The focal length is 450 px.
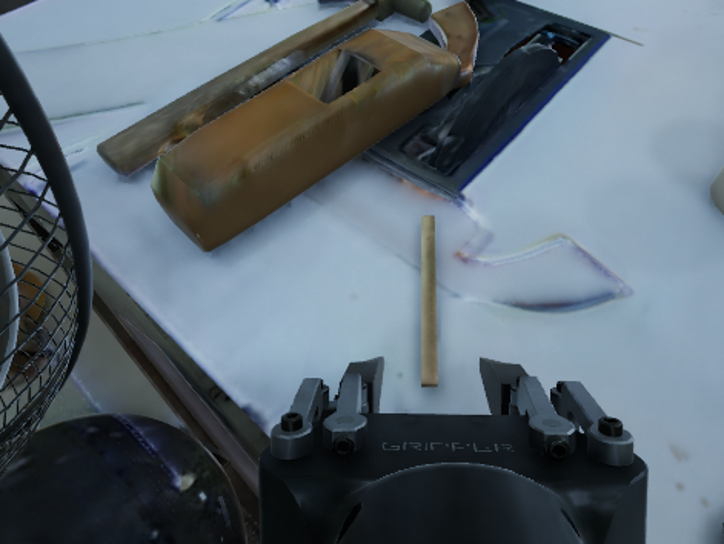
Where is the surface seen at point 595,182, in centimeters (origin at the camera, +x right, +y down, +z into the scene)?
(16.5, -6.3, 30.4)

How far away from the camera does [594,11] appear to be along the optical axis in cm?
41.5

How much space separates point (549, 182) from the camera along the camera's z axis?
0.308m

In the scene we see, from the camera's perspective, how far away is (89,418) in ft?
1.431

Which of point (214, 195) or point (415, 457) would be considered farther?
point (214, 195)

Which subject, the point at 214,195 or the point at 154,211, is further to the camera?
the point at 154,211

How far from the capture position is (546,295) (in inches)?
10.34

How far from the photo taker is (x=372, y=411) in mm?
170

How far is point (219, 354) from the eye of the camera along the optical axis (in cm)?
26.4

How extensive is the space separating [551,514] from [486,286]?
201mm

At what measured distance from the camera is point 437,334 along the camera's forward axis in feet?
0.844

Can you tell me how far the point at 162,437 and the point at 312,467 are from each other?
1.182 ft

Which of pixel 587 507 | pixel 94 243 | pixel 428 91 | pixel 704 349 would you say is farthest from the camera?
pixel 428 91

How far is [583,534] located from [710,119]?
1.216ft

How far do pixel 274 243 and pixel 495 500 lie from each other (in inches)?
9.76

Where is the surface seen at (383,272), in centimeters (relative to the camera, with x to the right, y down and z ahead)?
(1.4, 0.0, 28.2)

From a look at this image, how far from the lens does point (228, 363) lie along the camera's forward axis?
0.261 metres

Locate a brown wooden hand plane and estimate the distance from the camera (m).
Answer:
[308, 145], 0.288 m
